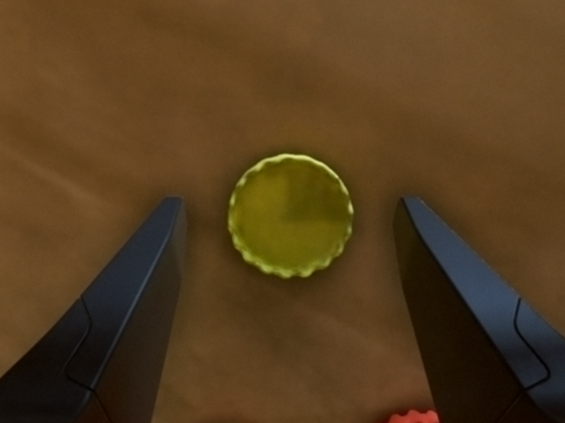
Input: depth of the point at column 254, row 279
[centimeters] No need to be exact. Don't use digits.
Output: Thirteen centimetres.
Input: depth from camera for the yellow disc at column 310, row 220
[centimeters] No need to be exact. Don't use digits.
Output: Twelve centimetres.
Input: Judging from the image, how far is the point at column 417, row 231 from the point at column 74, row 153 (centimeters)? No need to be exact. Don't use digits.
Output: Nine centimetres.
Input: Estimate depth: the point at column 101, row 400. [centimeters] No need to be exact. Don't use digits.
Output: Seven centimetres.
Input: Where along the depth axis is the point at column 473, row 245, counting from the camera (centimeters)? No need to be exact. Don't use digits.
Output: Thirteen centimetres.
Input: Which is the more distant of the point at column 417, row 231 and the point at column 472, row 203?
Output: The point at column 472, row 203.
